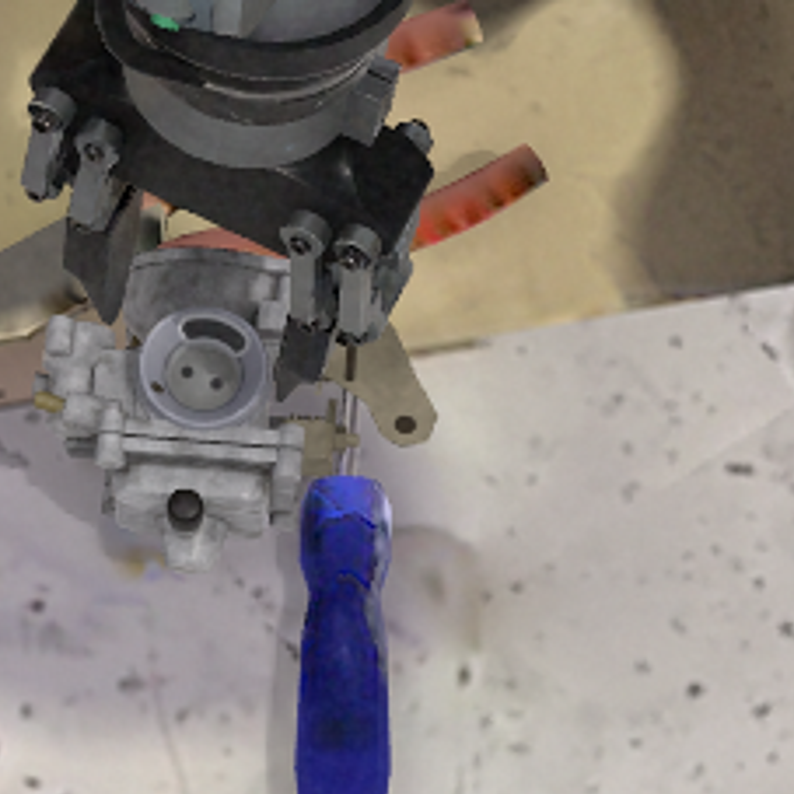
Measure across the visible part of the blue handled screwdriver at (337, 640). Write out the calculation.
Actual span: about 2.4 cm
Edges: (301, 640), (387, 640)
Span in pixels = 387 - 301 = 86 px
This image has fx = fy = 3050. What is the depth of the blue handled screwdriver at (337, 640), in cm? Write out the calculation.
Depth = focal length * actual span / span in pixels = 3050 * 2.4 / 86 = 85.1 cm
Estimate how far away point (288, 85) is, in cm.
64.0
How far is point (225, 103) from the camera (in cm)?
65.1
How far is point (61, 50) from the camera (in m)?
0.701
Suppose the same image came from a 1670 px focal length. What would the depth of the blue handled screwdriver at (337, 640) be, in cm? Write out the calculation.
Depth = focal length * actual span / span in pixels = 1670 * 2.4 / 86 = 46.6 cm
